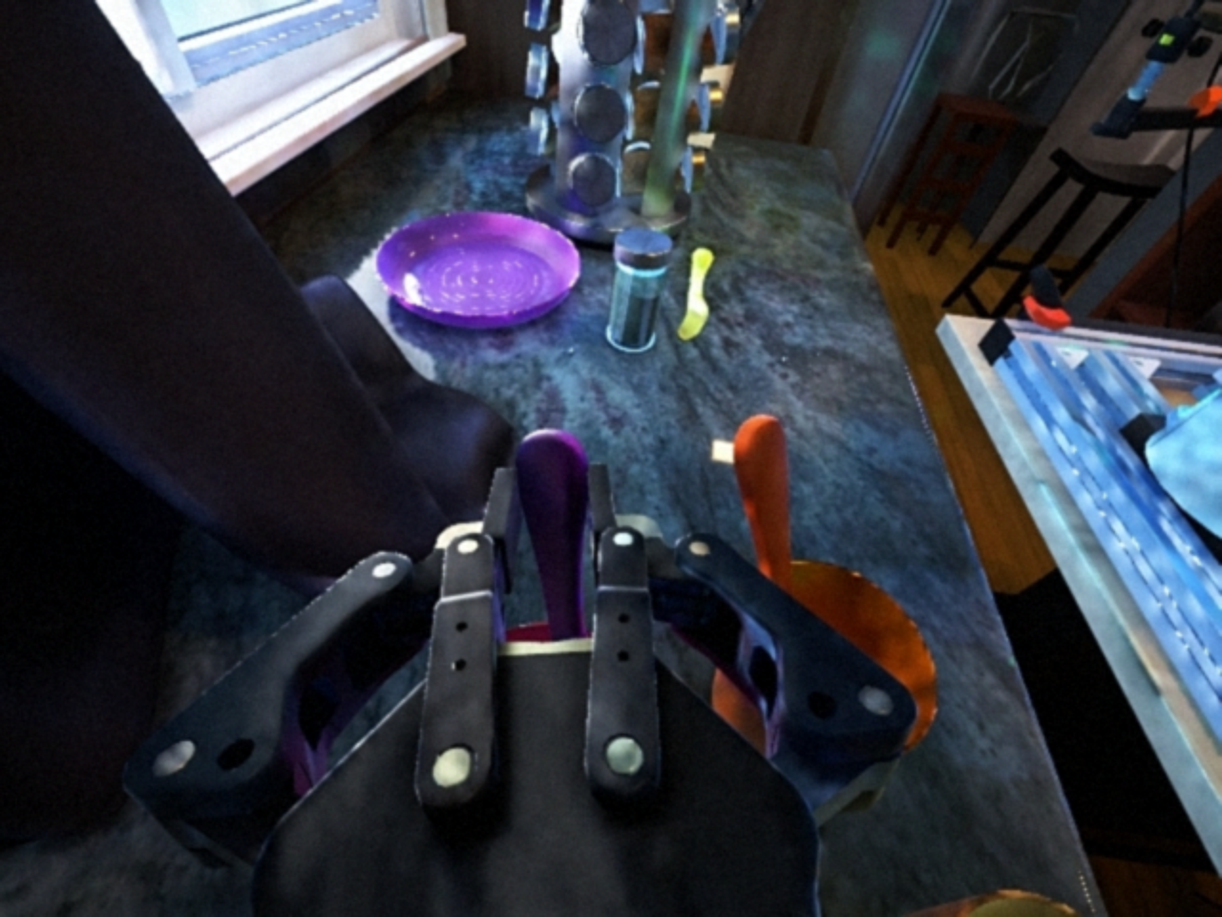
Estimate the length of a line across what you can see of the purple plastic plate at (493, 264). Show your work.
Real size ≈ 18.6 cm
Opposite edges: (376, 270), (579, 270)
Size in the image = 579 - 376 = 203 px
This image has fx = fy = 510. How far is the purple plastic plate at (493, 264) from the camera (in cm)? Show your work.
Distance from the camera = focal length × real size / size in the image = 510 × 18.6 / 203 = 46.7 cm
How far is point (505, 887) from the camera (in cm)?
6.8
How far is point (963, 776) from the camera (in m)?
0.252
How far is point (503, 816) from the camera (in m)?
0.075
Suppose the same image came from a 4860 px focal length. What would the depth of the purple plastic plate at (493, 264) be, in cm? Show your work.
Distance from the camera = focal length × real size / size in the image = 4860 × 18.6 / 203 = 445.3 cm
